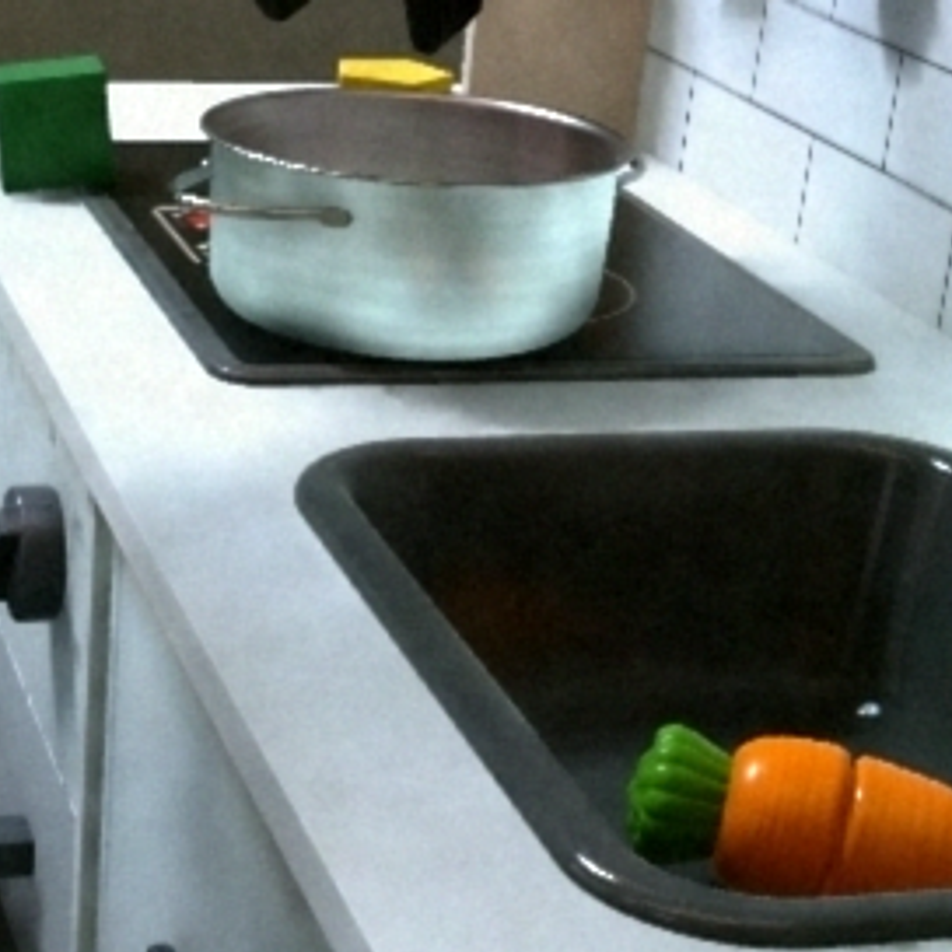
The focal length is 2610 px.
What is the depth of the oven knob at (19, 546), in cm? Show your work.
Physical size ≈ 3.8 cm
Edge pixels: (19, 487), (19, 622)
Size in the image = 622 - 487 = 135 px
Distance = focal length * physical size / size in the image = 2610 * 3.8 / 135 = 73.5 cm
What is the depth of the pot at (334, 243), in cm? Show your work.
Physical size ≈ 12.0 cm
Edge pixels: (171, 201), (606, 241)
Size in the image = sqrt((606 - 171)^2 + (241 - 201)^2) = 437 px
Distance = focal length * physical size / size in the image = 2610 * 12.0 / 437 = 71.7 cm
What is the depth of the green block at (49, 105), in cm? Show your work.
Physical size ≈ 4.2 cm
Edge pixels: (44, 60), (58, 188)
Size in the image = sqrt((58 - 44)^2 + (188 - 60)^2) = 129 px
Distance = focal length * physical size / size in the image = 2610 * 4.2 / 129 = 85.0 cm
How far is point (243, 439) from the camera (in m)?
0.65
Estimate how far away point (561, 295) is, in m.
0.70
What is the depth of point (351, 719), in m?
0.50
